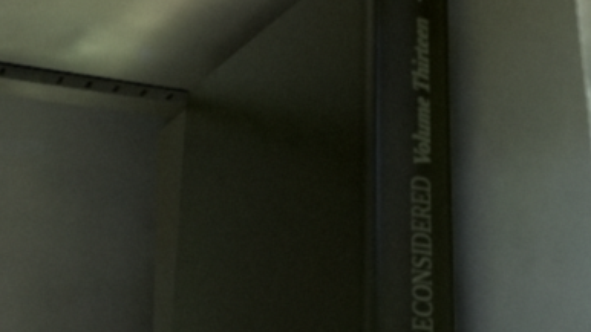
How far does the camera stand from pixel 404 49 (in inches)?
9.71

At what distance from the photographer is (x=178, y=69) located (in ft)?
1.411

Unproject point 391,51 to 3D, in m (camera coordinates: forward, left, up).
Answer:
(0.246, -0.026, 0.031)

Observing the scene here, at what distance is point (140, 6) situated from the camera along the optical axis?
36.4cm

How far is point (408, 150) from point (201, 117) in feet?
0.464

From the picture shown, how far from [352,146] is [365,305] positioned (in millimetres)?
44

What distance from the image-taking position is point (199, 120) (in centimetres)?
36.4

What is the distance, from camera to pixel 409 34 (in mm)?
248

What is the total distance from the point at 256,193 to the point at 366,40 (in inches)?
2.93

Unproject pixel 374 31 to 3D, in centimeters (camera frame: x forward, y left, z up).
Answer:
(24.9, -2.1, 3.7)

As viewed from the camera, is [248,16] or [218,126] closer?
[218,126]

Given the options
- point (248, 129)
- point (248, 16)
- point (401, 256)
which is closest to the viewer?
point (401, 256)

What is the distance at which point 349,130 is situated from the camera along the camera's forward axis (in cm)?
25.3

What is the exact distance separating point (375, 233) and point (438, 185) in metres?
0.022

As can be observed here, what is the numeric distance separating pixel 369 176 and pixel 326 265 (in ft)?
0.099

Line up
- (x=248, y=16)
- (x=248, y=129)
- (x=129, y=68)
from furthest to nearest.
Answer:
(x=129, y=68), (x=248, y=16), (x=248, y=129)

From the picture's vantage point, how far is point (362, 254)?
238 millimetres

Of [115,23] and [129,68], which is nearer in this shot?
[115,23]

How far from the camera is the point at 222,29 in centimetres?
38.8

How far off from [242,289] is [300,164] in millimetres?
52

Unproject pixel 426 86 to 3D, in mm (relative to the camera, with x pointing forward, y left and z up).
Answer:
(246, -35, 21)

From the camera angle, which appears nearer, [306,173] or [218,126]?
[306,173]

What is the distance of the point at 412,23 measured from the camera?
249 mm
